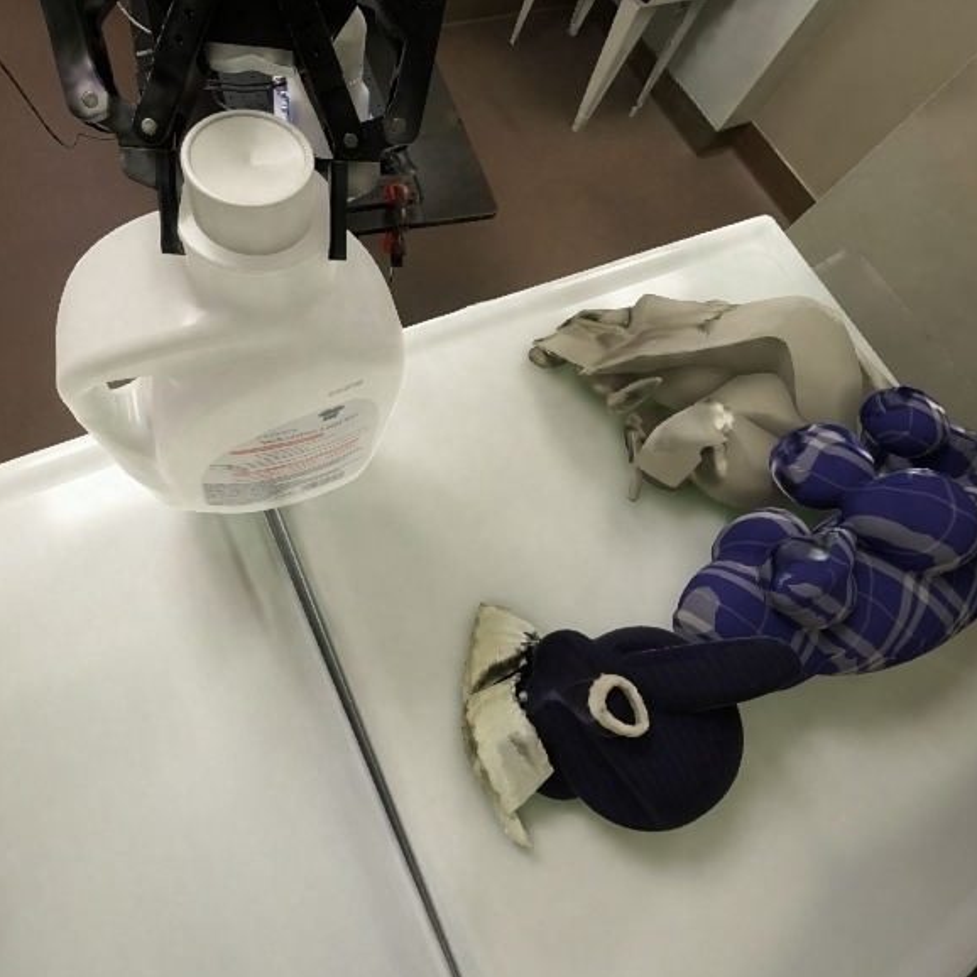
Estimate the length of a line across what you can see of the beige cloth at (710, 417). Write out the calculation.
Actual size ≈ 18.1 cm
Endpoints: (710, 496), (712, 300)
Apparent size = √((712 - 710)² + (496 - 300)²) = 196 px
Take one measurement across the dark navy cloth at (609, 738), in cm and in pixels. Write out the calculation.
Actual size ≈ 19.5 cm
Endpoints: (461, 721), (741, 754)
Apparent size = √((741 - 461)² + (754 - 721)²) = 282 px
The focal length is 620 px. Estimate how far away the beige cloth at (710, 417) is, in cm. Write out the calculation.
Depth = focal length · actual size / apparent size = 620 · 18.1 / 196 = 57.3 cm
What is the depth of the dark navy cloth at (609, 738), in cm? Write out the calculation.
Depth = focal length · actual size / apparent size = 620 · 19.5 / 282 = 42.9 cm
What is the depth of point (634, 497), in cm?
56.1
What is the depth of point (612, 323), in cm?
62.8
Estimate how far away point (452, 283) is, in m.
2.033
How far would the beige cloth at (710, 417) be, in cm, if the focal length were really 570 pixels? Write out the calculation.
Depth = focal length · actual size / apparent size = 570 · 18.1 / 196 = 52.6 cm
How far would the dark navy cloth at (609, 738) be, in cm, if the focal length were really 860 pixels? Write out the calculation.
Depth = focal length · actual size / apparent size = 860 · 19.5 / 282 = 59.5 cm
